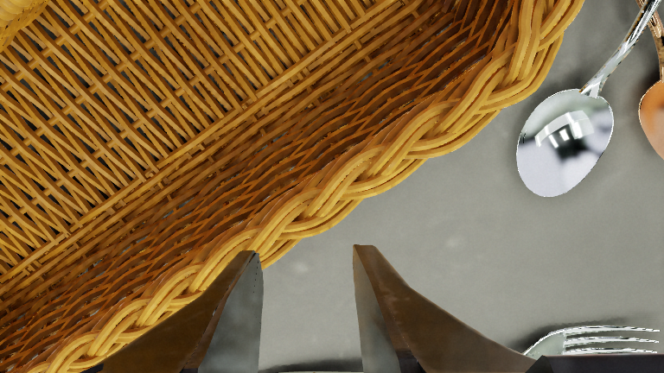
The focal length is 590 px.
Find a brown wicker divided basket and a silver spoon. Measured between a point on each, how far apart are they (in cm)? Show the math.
Brown wicker divided basket: pixel (528, 59), depth ≈ 15.9 cm
Silver spoon: pixel (554, 135), depth ≈ 23.4 cm
Difference across the image ≈ 3.8 cm
Depth difference = 23.4 - 15.9 = 7.5 cm
Straight-line distance = sqrt(difference across the image^2 + depth difference^2) = sqrt(3.8^2 + 7.5^2) = 8.4 cm
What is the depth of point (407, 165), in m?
0.176
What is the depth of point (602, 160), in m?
0.241
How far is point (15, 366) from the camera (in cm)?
23.5
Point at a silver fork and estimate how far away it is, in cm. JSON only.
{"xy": [552, 340], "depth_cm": 28.0}
